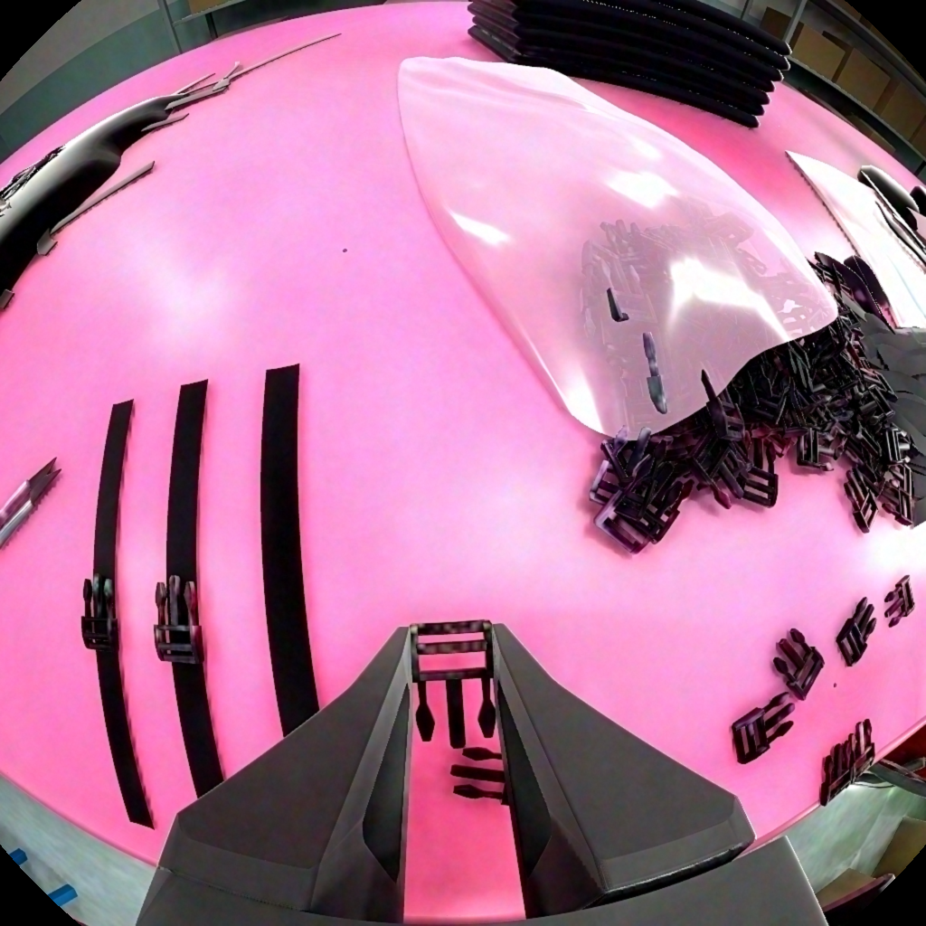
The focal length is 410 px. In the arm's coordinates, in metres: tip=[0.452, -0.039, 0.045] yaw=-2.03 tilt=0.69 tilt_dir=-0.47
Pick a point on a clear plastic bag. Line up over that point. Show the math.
Clear plastic bag: pixel (573, 191)
Going straight down, the gripper lands at: (451, 632)
Gap right in the image: about 0.067 m
Gap up in the image: about 0.192 m
Image right, in the arm's axes = (cos(yaw), sin(yaw)) = (cos(-2.03), sin(-2.03)) = (-0.443, -0.896)
Image up, in the arm's axes = (-sin(yaw), cos(yaw)) = (0.896, -0.443)
Move = gap right * image right + gap up * image up = 0.067 * (-0.443, -0.896) + 0.192 * (0.896, -0.443) = (0.142, -0.145) m
Target = tip + move = (0.452, -0.039) + (0.142, -0.145) = (0.594, -0.184) m
Distance to move = sqrt(0.142^2 + (-0.145)^2) = 0.203 m
Lined up to begin with (within 0.02 m)? 0.203 >= 0.02, so no
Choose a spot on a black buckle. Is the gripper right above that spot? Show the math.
Black buckle: pixel (174, 592)
Going straight down, the gripper lands at: (451, 632)
Gap right in the image: about -0.112 m
Gap up in the image: about 0.010 m
Image right, in the arm's axes = (cos(yaw), sin(yaw)) = (cos(-2.03), sin(-2.03)) = (-0.443, -0.896)
Image up, in the arm's axes = (-sin(yaw), cos(yaw)) = (0.896, -0.443)
Move = gap right * image right + gap up * image up = -0.112 * (-0.443, -0.896) + 0.010 * (0.896, -0.443) = (0.059, 0.096) m
Target = tip + move = (0.452, -0.039) + (0.059, 0.096) = (0.511, 0.057) m
Distance to move = sqrt(0.059^2 + 0.096^2) = 0.113 m
Lined up (within 0.02 m)? 0.113 >= 0.02, so no
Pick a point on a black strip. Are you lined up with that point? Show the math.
Black strip: pixel (181, 513)
Going straight down, the gripper lands at: (451, 632)
Gap right in the image: about -0.115 m
Gap up in the image: about 0.045 m
Image right, in the arm's axes = (cos(yaw), sin(yaw)) = (cos(-2.03), sin(-2.03)) = (-0.443, -0.896)
Image up, in the arm's axes = (-sin(yaw), cos(yaw)) = (0.896, -0.443)
Move = gap right * image right + gap up * image up = -0.115 * (-0.443, -0.896) + 0.045 * (0.896, -0.443) = (0.091, 0.083) m
Target = tip + move = (0.452, -0.039) + (0.091, 0.083) = (0.543, 0.044) m
Distance to move = sqrt(0.091^2 + 0.083^2) = 0.123 m
Lined up (within 0.02 m)? 0.123 >= 0.02, so no
